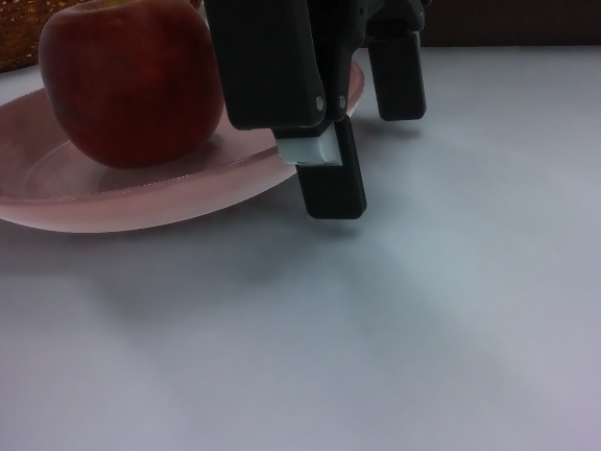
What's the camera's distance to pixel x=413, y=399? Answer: 15.4 cm
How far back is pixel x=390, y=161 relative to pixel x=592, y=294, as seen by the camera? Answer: 9.6 cm
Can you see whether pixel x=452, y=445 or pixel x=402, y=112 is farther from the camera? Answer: Pixel x=402, y=112
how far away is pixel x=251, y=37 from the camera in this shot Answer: 17.0 cm
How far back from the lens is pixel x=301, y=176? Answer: 21.9 cm
